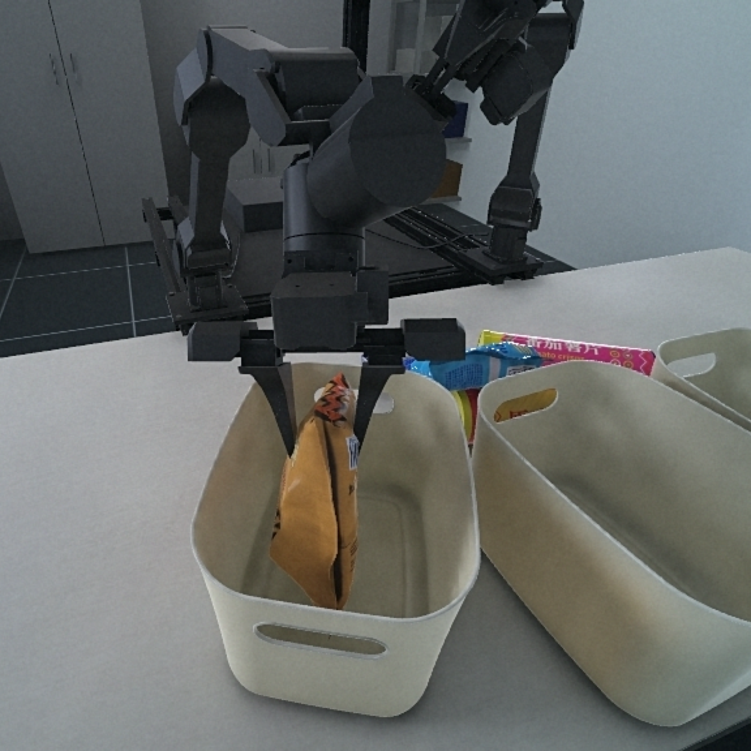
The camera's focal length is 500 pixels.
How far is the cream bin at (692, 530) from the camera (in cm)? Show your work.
True span ≈ 28.0 cm
Opposite edges: (636, 371), (636, 718)
Span in pixels = 718 - 371 = 347 px
Depth = focal length · true span / span in pixels = 500 · 28.0 / 347 = 40.3 cm
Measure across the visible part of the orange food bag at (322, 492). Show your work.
True span ≈ 18.0 cm
Opposite edges: (306, 593), (342, 375)
Span in pixels = √((342 - 306)² + (593 - 375)²) = 221 px
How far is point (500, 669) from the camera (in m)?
0.387
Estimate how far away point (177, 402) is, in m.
0.674
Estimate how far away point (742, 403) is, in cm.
56.5
